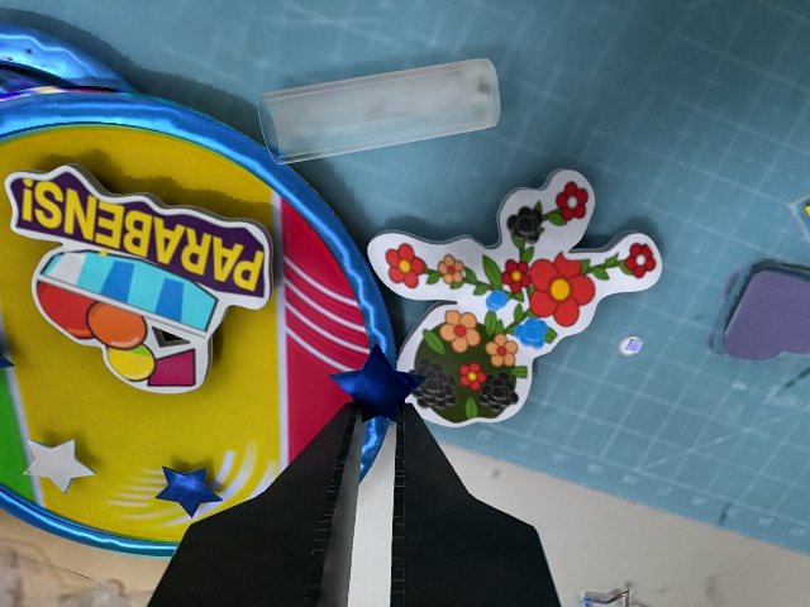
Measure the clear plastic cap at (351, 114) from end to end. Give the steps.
Actual size ≈ 4.2 cm
Endpoints: (262, 130), (498, 90)
Size in pixels = √((498 − 262)² + (130 − 90)²) = 239 px
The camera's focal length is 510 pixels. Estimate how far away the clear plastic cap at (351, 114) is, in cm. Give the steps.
Depth = focal length × actual size / size in pixels = 510 × 4.2 / 239 = 9.0 cm
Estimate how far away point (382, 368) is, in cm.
7.7
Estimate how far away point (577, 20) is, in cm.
9.5
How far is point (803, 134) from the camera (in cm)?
10.2
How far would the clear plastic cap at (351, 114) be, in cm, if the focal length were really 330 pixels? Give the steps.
Depth = focal length × actual size / size in pixels = 330 × 4.2 / 239 = 5.8 cm
